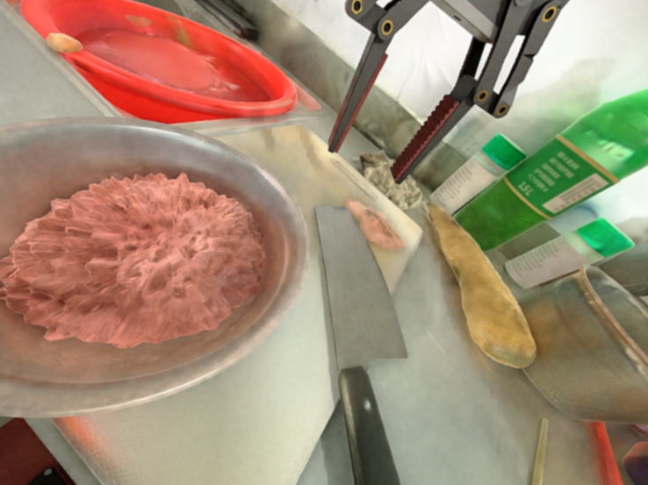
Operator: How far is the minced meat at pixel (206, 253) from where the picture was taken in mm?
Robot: 143 millimeters
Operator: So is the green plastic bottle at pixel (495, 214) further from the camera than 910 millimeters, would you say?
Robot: no
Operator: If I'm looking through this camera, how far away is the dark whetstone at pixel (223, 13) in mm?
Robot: 525 millimeters
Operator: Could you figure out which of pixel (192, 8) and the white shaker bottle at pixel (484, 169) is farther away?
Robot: pixel (192, 8)
